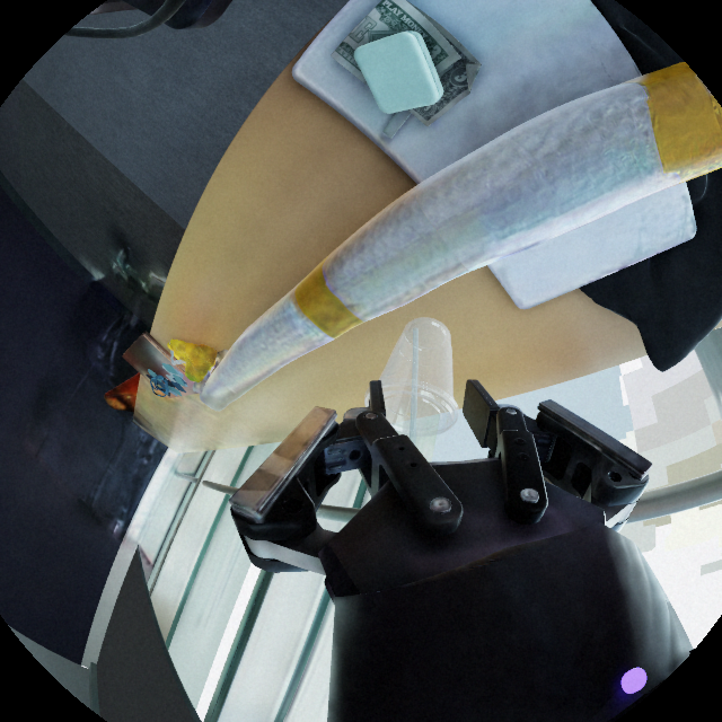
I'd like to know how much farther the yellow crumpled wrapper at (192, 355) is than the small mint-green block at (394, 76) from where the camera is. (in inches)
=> 16.6 inches
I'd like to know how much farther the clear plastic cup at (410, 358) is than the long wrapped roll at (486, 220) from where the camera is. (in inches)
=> 5.1 inches
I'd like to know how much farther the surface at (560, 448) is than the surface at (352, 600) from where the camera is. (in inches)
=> 2.4 inches
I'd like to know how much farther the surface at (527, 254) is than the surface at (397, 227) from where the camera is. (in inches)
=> 1.5 inches
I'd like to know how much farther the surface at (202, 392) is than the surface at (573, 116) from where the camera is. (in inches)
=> 19.3 inches
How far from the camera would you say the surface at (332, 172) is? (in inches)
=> 9.2 inches
